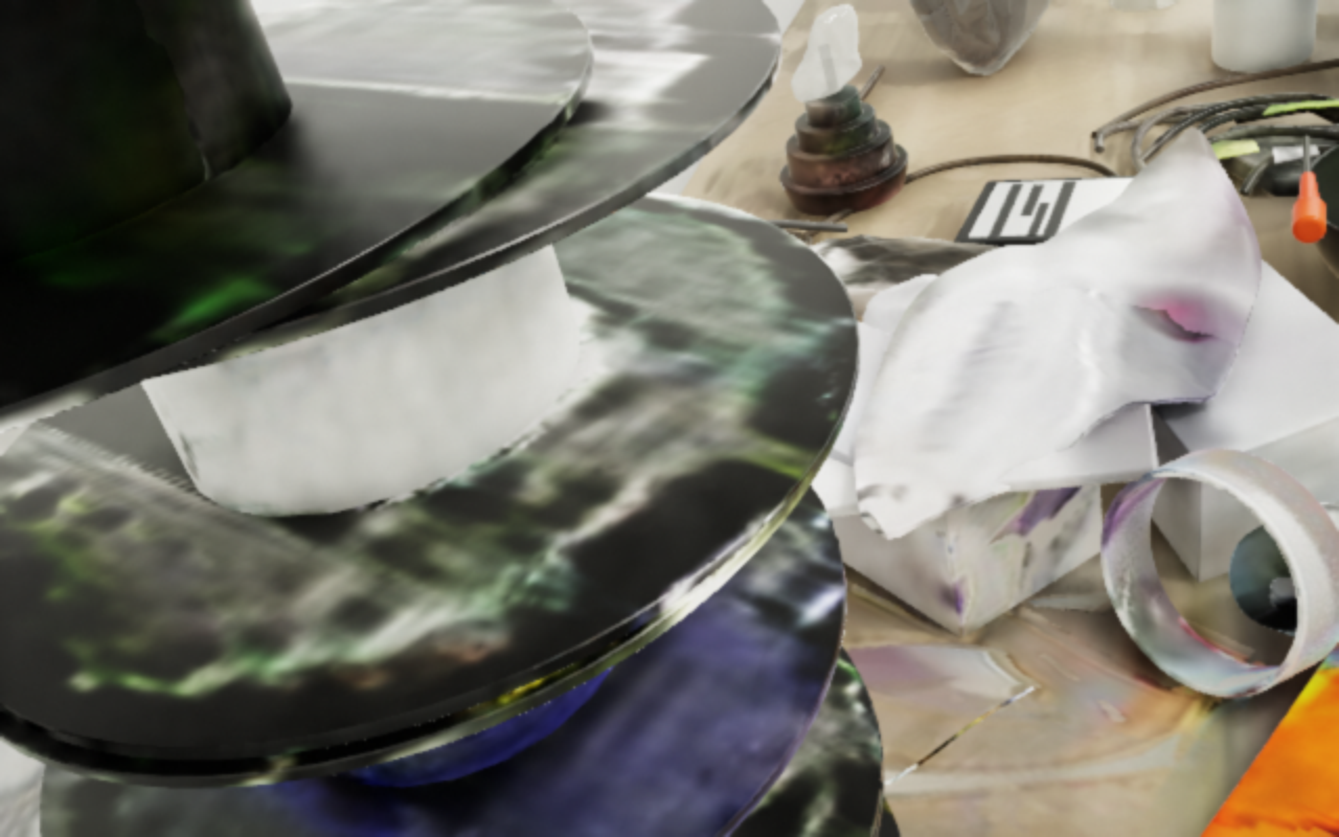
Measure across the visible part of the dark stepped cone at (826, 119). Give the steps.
Actual size ≈ 11.6 cm
Opposite edges: (803, 58), (860, 211)
Size in pixels = √((860 - 803)² + (211 - 58)²) = 163 px
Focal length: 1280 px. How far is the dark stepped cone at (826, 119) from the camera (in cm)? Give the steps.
Depth = focal length × actual size / size in pixels = 1280 × 11.6 / 163 = 91.1 cm
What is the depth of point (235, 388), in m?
0.238
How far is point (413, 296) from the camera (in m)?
0.176
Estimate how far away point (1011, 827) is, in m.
0.485
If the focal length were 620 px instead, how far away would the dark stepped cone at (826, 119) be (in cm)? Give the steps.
Depth = focal length × actual size / size in pixels = 620 × 11.6 / 163 = 44.1 cm
